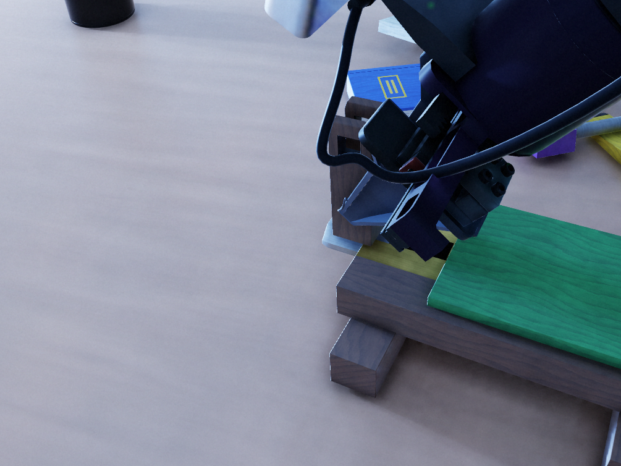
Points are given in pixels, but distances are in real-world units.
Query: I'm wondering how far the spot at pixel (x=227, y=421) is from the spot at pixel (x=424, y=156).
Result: Approximately 160 mm.
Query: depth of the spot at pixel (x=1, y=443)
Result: Approximately 313 mm.
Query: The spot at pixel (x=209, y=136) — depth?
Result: Approximately 500 mm.
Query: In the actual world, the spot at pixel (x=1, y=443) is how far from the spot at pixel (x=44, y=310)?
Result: Approximately 84 mm.
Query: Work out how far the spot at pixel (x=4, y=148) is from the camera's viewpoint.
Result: Approximately 504 mm.
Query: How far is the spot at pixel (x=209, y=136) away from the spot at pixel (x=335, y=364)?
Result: Approximately 245 mm.
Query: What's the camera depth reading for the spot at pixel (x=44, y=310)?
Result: Approximately 376 mm.
